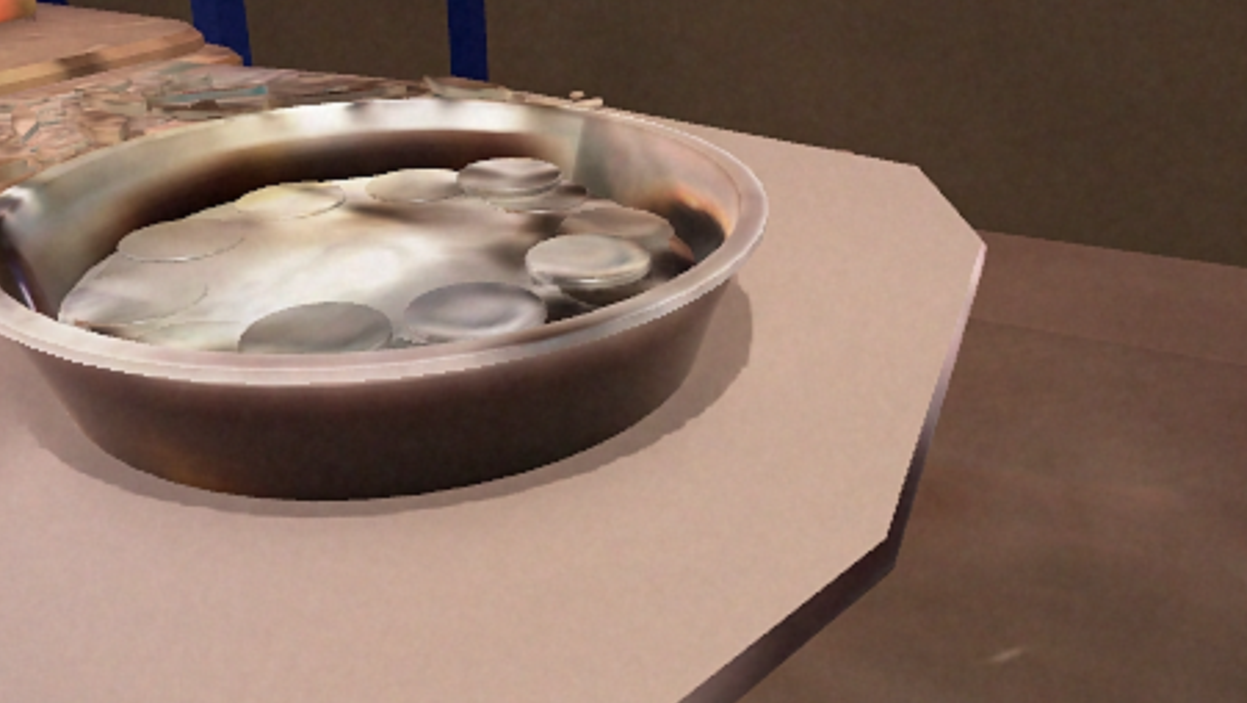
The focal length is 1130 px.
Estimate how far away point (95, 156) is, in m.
0.243
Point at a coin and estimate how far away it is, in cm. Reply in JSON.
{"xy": [499, 184], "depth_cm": 26.1}
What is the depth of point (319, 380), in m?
0.155
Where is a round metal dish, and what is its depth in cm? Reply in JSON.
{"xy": [358, 422], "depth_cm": 16.5}
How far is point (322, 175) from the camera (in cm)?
27.9
